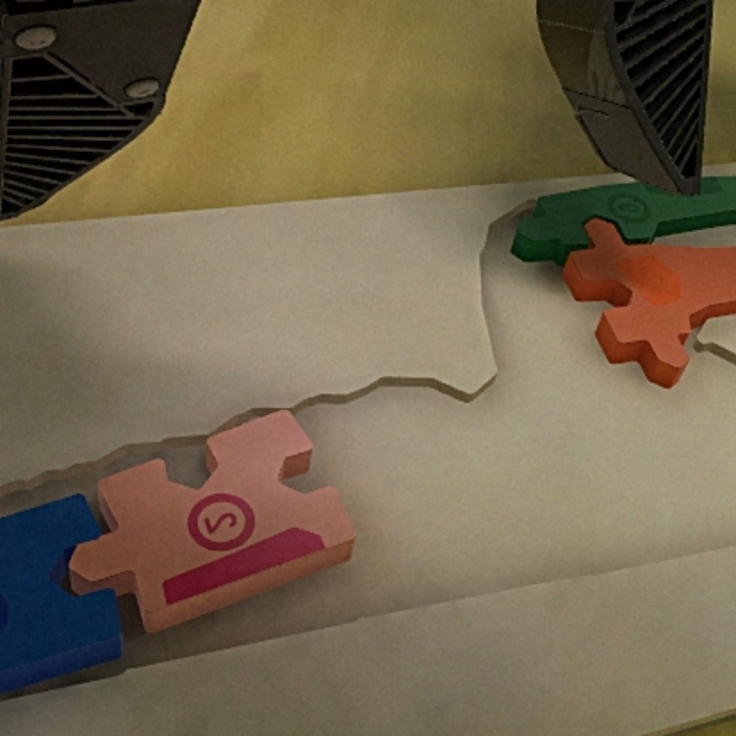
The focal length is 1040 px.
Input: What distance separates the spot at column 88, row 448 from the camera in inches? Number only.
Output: 7.5
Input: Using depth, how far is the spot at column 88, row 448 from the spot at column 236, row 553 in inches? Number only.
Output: 1.4
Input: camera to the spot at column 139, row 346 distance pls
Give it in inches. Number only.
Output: 8.1
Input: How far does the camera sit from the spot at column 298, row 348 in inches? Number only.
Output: 8.3
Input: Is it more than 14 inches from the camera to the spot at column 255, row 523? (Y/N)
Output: N
